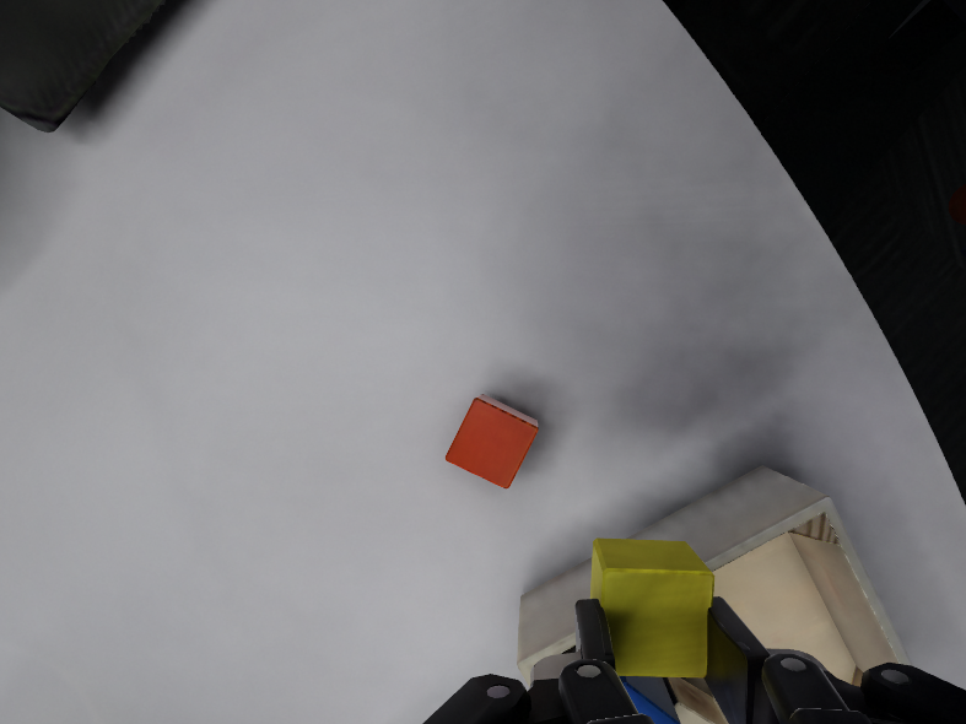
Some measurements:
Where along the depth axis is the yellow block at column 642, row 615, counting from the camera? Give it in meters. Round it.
From where the picture was taken, the yellow block at column 642, row 615 is about 0.15 meters away.
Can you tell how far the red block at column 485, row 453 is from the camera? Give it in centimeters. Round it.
The red block at column 485, row 453 has a depth from the camera of 23 centimeters.
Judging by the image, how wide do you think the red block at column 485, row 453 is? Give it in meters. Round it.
The real width of the red block at column 485, row 453 is roughly 0.03 meters.
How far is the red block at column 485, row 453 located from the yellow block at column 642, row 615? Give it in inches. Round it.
The distance separating the red block at column 485, row 453 and the yellow block at column 642, row 615 is roughly 4 inches.
